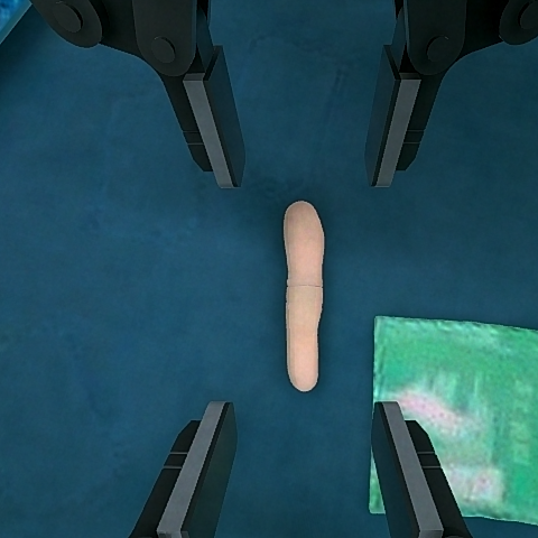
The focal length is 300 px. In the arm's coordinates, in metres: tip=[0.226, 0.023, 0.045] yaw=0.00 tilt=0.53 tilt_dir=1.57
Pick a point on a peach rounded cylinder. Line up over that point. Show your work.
Peach rounded cylinder: pixel (309, 306)
Where the gripper would land: (305, 392)
Error right in the image ≈ 0.002 m
Error up in the image ≈ 0.041 m
Image right, in the arm's axes = (cos(yaw), sin(yaw)) = (cos(0.00), sin(0.00)) = (1.000, 0.000)
Image up, in the arm's axes = (-sin(yaw), cos(yaw)) = (0.000, 1.000)
Move = error right × image right + error up × image up = 0.002 × (1.000, 0.000) + 0.041 × (0.000, 1.000) = (0.002, 0.041) m
New position = tip + move = (0.226, 0.023) + (0.002, 0.041) = (0.228, 0.064) m
Length of the move = √(0.002² + 0.041²) = 0.041 m
Lined up already (within 0.02 m)? 0.041 ≥ 0.02, so no
